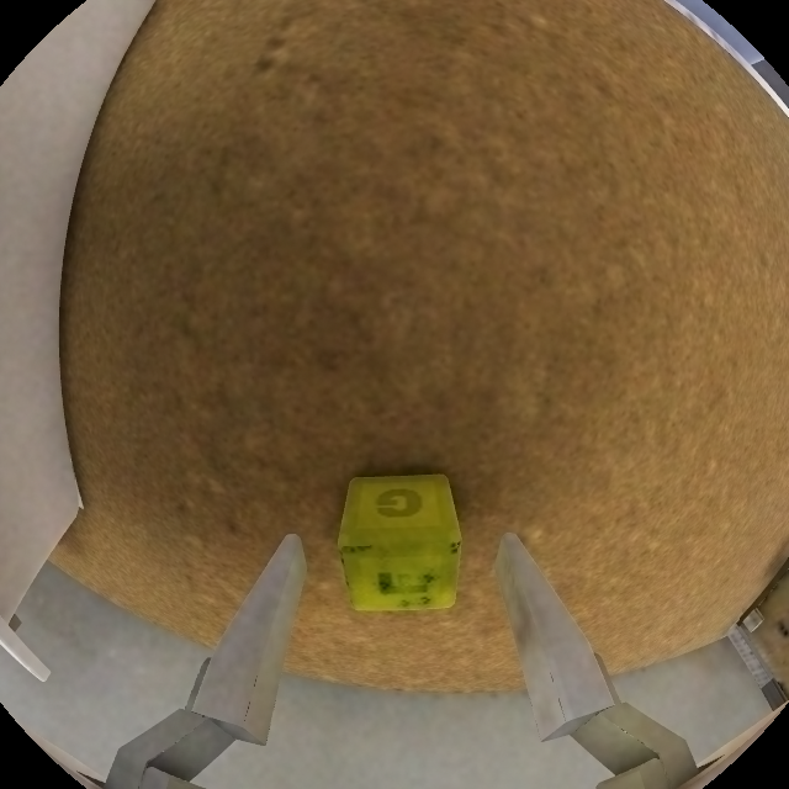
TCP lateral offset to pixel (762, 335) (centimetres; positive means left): -18.8
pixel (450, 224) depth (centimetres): 9.6
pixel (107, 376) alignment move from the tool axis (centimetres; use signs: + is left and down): 12.6, -5.7
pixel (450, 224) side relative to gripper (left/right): right
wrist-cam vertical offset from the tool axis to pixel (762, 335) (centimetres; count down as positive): -8.1
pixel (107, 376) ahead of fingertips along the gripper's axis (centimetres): 2.5
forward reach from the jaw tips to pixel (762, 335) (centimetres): 2.4
